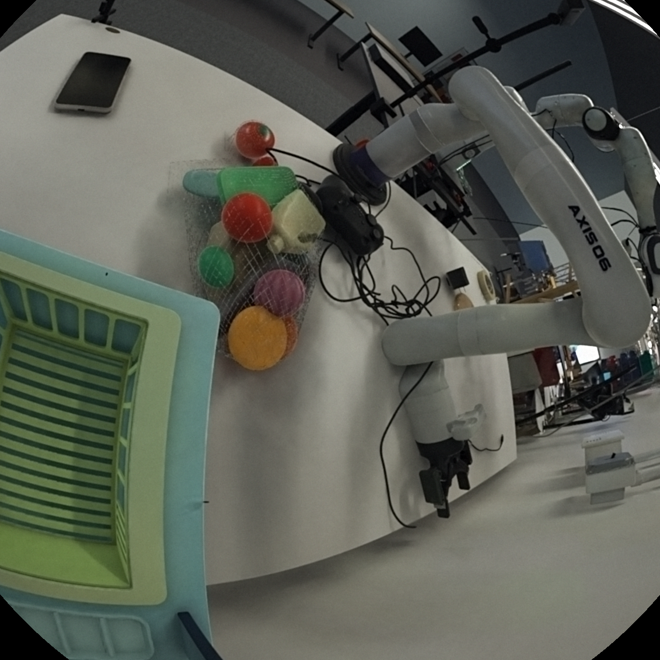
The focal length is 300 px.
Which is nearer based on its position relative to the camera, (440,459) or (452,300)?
(440,459)

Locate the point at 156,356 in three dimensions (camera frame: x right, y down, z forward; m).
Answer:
(-0.098, 0.016, 0.148)

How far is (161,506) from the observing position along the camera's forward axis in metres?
0.125

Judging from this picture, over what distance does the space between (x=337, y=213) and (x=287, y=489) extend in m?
0.371

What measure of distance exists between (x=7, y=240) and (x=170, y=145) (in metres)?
0.275

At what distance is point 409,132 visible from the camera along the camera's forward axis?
0.438 meters

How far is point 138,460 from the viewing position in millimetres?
126

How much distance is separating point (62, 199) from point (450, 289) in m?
0.808

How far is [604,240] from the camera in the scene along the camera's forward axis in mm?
221

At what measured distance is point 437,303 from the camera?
659 mm

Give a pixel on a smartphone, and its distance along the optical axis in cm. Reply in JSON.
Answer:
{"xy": [102, 90], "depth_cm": 21.4}

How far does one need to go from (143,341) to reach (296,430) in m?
0.219

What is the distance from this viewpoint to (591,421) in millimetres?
1183

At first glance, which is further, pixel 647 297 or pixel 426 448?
pixel 426 448

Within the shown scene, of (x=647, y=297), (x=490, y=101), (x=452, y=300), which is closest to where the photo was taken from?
(x=647, y=297)

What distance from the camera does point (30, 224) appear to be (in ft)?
0.546

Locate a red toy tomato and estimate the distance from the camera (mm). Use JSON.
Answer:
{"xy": [271, 141], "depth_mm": 351}

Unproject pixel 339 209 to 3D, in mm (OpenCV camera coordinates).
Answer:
(15, -178, 413)

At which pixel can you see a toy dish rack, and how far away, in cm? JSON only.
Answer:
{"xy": [147, 497], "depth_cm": 12.2}

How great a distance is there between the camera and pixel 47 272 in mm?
109
